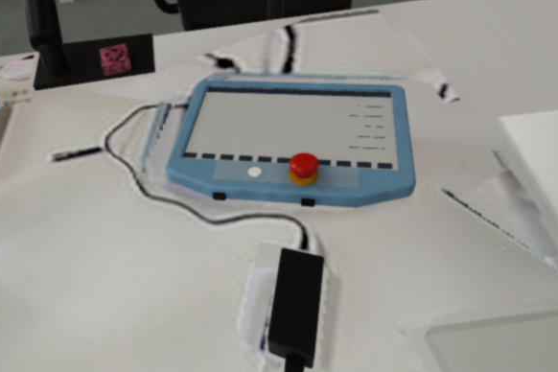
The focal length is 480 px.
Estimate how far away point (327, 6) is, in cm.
121.5
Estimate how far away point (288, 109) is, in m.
0.662
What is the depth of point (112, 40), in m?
0.851
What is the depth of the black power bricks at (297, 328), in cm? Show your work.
Real size ≈ 4.6 cm
Edges: (269, 326), (317, 331)
Size in the image = √((317 - 269)² + (331 - 326)²) = 48 px
Distance = focal length × real size / size in the image = 480 × 4.6 / 48 = 46.0 cm
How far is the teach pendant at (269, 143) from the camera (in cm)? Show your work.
Real size ≈ 29.8 cm
Edges: (175, 141), (412, 147)
Size in the image = √((412 - 175)² + (147 - 141)²) = 237 px
Distance = focal length × real size / size in the image = 480 × 29.8 / 237 = 60.4 cm
